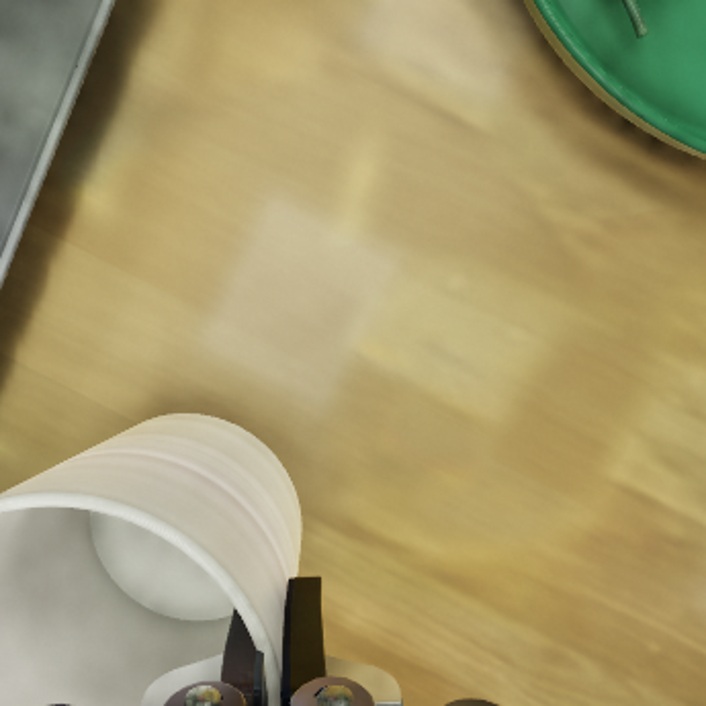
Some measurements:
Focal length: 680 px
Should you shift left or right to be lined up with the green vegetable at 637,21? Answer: right
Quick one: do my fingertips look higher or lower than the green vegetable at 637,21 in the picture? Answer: lower
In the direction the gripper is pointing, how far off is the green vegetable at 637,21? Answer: 5 cm
